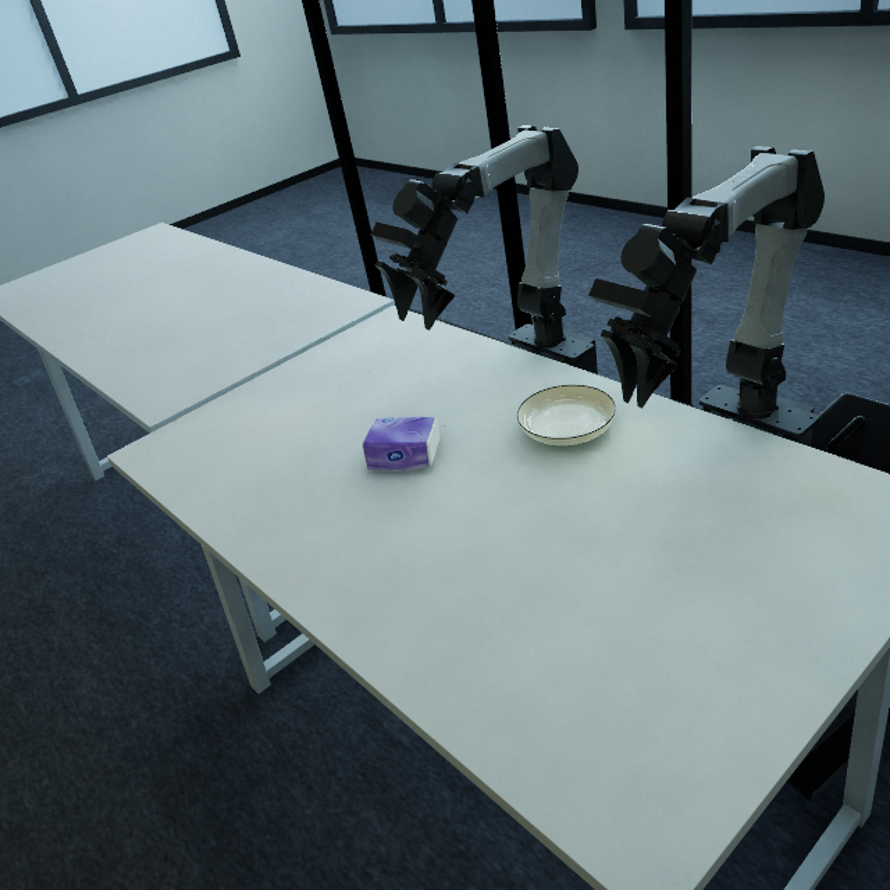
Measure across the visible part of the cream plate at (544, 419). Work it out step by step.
Actual size ~ 18.0 cm
Opposite edges: (517, 415), (614, 415)
Size in the image = 614 - 517 = 97 px
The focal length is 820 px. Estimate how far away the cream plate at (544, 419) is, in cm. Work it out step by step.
Depth = focal length * actual size / size in the image = 820 * 18.0 / 97 = 152.2 cm
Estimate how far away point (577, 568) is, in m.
1.228
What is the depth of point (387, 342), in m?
1.953
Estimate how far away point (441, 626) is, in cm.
117.8
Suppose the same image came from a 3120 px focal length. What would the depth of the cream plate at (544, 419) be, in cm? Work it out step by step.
Depth = focal length * actual size / size in the image = 3120 * 18.0 / 97 = 579.0 cm
